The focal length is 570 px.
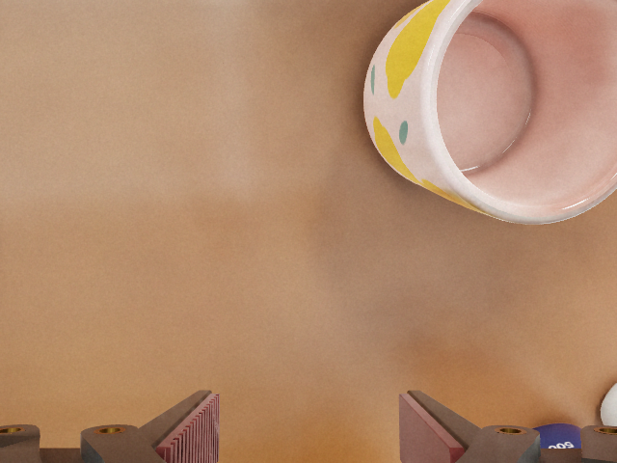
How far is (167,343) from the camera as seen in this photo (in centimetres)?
32.0

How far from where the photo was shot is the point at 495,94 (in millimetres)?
298

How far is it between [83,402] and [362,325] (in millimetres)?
165

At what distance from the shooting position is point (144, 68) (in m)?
0.286

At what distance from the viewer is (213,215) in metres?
0.307

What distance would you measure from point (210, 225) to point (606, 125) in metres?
0.195

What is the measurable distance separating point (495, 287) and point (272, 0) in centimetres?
20.2

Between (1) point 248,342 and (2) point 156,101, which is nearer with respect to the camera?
(2) point 156,101

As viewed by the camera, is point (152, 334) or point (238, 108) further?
point (152, 334)

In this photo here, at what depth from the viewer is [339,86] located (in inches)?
11.74

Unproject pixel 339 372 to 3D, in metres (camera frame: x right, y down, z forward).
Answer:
(0.018, 0.083, 0.336)

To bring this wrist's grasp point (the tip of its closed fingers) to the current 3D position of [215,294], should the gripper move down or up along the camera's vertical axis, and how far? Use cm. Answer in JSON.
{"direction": "up", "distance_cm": 2.9}

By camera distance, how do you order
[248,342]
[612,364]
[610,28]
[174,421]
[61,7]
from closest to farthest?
1. [174,421]
2. [610,28]
3. [61,7]
4. [248,342]
5. [612,364]

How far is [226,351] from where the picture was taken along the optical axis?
32.5cm

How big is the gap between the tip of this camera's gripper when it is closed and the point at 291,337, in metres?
0.137

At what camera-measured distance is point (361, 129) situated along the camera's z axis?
11.99 inches

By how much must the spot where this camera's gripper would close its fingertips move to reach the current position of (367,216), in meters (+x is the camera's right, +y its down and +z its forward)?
(0.033, -0.073, 0.125)

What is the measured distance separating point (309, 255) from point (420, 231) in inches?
2.52

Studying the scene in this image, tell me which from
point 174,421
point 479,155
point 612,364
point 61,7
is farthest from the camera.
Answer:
point 612,364

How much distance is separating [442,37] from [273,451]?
0.840 feet

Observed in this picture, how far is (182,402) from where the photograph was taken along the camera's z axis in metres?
0.167

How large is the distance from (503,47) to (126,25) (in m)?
0.191

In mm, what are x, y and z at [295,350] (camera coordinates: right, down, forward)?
(-8, 69, 329)

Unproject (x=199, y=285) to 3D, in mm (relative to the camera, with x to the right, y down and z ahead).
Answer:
(-60, 30, 314)

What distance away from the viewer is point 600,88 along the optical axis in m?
0.244

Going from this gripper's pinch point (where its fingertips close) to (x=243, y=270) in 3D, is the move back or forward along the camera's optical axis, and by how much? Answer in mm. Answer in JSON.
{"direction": "forward", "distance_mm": 125}

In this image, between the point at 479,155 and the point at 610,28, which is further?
the point at 479,155
